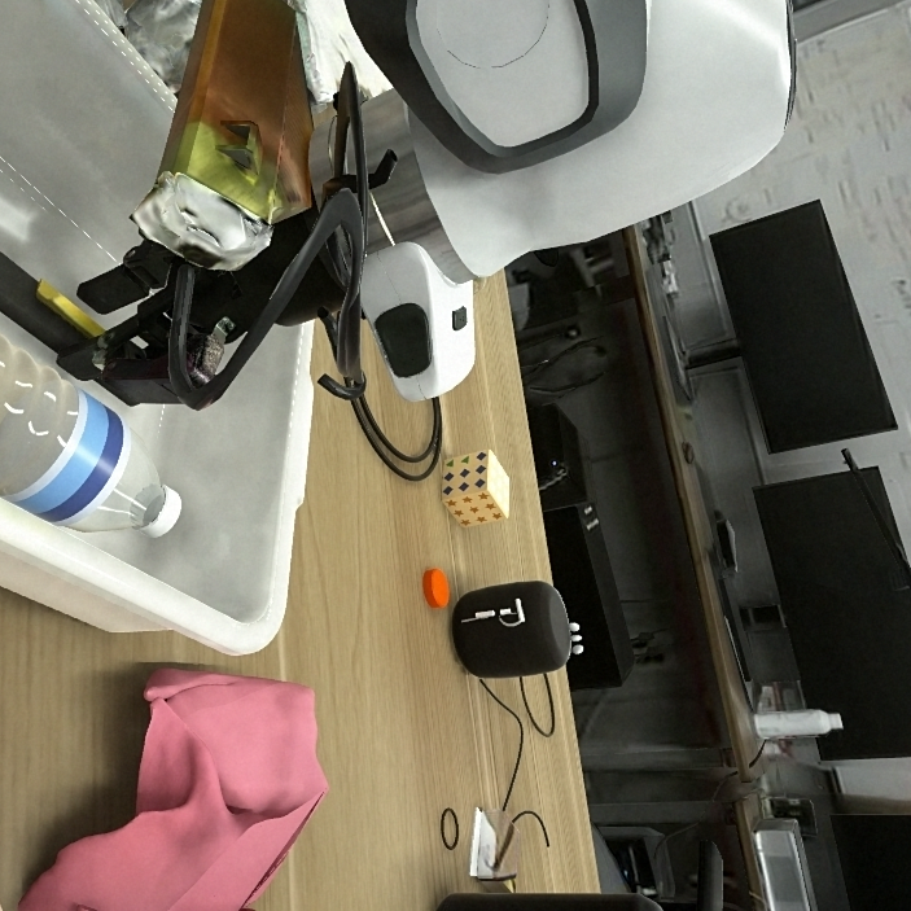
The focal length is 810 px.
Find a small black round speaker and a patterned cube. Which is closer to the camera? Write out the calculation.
Small black round speaker: pixel (526, 630), depth ≈ 76.8 cm
Patterned cube: pixel (461, 484), depth ≈ 86.8 cm
Compare the depths: 76.8 < 86.8
Answer: small black round speaker
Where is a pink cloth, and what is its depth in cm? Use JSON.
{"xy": [257, 745], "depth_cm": 41.8}
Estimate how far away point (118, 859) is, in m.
0.36
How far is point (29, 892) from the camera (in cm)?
35.4
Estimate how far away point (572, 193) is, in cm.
30.2
